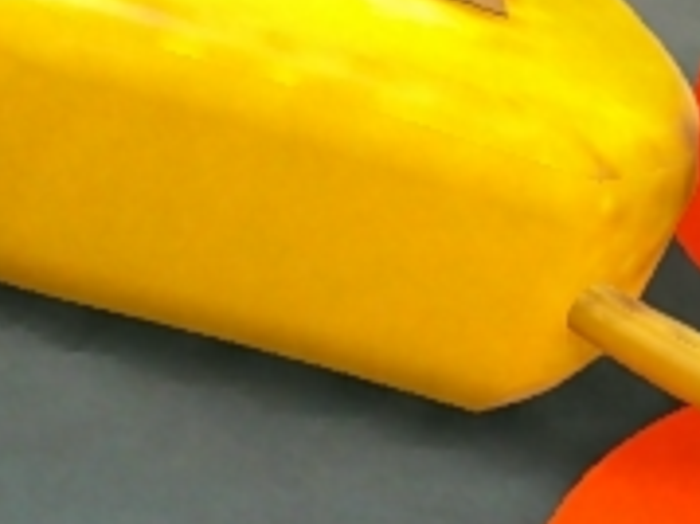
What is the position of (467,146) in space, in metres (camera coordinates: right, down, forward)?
(0.011, -0.011, 0.403)

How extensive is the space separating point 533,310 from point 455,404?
0.044ft

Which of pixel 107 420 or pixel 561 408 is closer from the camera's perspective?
pixel 107 420

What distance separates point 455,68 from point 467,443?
0.125 feet

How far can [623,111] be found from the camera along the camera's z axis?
16.48 inches

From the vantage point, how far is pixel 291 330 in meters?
0.409

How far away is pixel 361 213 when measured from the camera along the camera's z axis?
0.403 metres

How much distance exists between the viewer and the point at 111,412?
1.282 ft

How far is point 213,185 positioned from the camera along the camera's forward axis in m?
0.397

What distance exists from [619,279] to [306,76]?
4.4cm

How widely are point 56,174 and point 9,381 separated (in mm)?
20

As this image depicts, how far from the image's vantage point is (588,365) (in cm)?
44.6

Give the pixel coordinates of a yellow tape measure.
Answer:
(514, 193)

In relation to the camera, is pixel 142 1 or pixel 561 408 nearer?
pixel 142 1

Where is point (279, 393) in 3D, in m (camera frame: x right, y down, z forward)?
(-0.007, 0.013, 0.409)

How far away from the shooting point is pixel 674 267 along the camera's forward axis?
480 mm

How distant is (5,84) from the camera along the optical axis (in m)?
0.388
